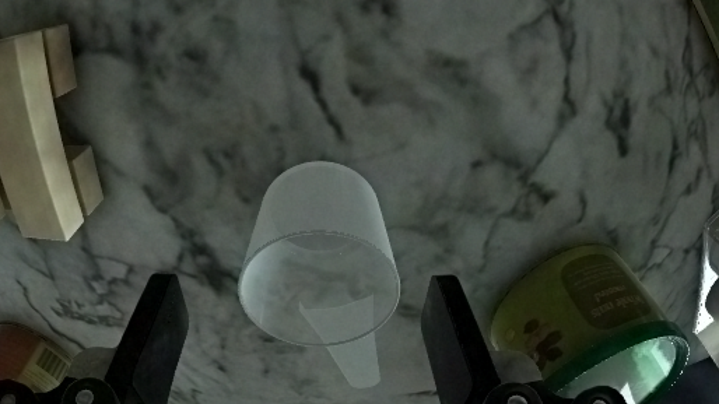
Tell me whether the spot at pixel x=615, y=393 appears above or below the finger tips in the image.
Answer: below
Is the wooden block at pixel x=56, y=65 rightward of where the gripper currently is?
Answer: no
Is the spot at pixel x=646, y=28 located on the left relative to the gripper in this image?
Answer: no
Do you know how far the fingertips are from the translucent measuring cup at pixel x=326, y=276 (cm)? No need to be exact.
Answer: approximately 4 cm
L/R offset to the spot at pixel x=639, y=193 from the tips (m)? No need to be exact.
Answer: 0.16 m to the right
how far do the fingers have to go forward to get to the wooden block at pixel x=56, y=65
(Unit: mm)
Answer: approximately 35 mm
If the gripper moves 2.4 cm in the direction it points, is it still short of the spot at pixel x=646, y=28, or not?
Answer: yes
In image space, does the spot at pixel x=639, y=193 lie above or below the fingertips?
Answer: above
